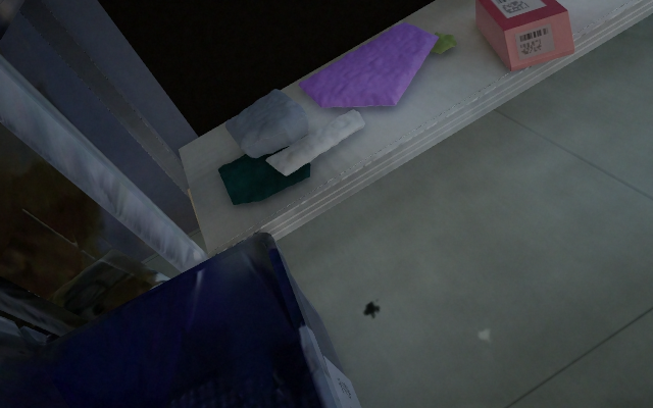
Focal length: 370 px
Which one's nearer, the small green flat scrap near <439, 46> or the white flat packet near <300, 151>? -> The white flat packet.
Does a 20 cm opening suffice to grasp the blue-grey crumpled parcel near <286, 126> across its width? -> Yep.
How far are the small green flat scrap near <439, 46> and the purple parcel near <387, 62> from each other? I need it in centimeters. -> 11.8 cm.
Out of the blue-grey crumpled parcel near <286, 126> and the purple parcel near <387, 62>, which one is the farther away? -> The purple parcel.
